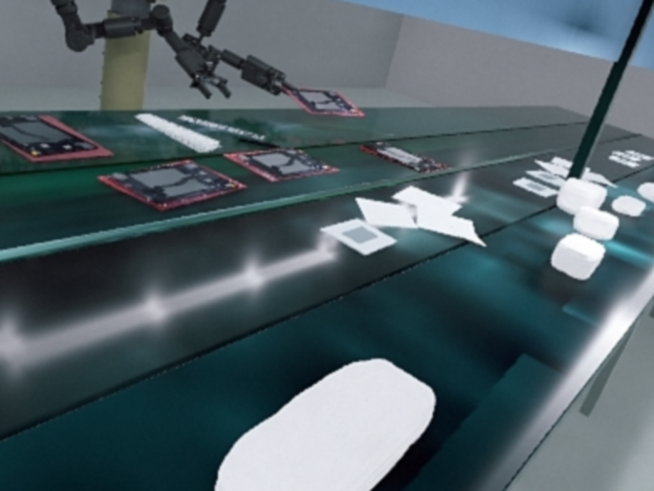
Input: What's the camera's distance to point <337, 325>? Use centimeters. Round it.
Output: 97 centimetres.
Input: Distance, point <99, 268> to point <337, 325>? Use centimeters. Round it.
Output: 40 centimetres.
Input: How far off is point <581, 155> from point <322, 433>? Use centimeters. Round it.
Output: 159 centimetres.
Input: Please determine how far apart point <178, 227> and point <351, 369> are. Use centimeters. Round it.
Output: 54 centimetres.
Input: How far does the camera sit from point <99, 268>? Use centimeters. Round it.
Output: 98 centimetres.
